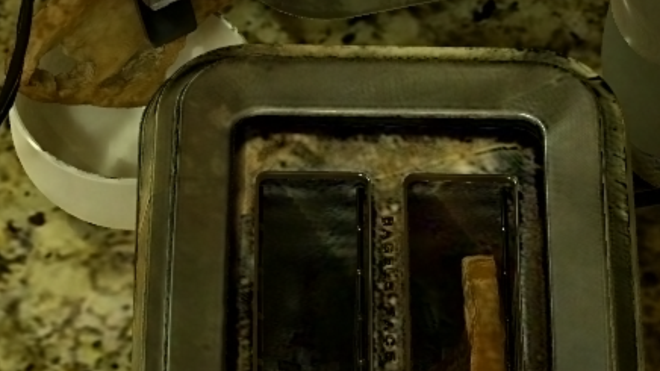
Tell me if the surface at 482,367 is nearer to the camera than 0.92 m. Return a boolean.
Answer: False
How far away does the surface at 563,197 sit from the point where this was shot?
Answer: The surface at 563,197 sits about 1.43 m away.
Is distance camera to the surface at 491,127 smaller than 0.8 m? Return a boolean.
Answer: False
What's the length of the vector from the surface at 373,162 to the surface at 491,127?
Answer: They're about 0.05 m apart.
